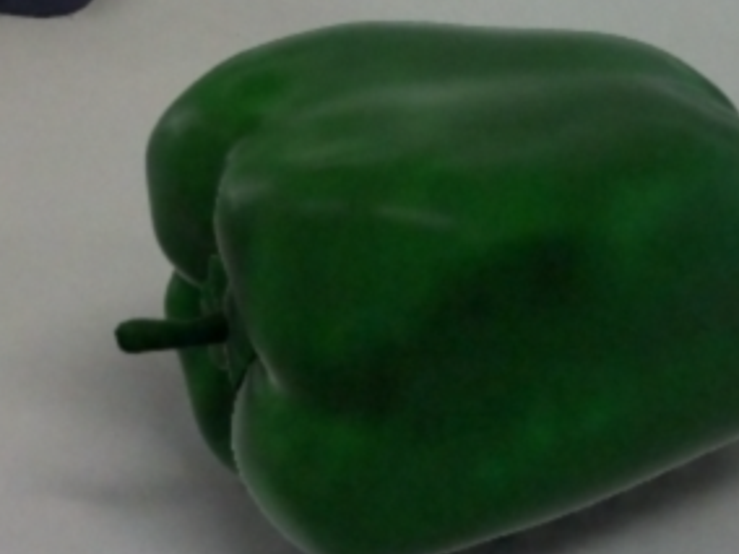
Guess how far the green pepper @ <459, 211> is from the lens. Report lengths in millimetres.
around 565 mm
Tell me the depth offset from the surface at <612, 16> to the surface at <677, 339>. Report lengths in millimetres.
around -162 mm
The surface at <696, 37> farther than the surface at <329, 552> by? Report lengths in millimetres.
around 158 mm
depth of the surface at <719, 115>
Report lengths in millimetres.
around 599 mm
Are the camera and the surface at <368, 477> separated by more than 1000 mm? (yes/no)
no
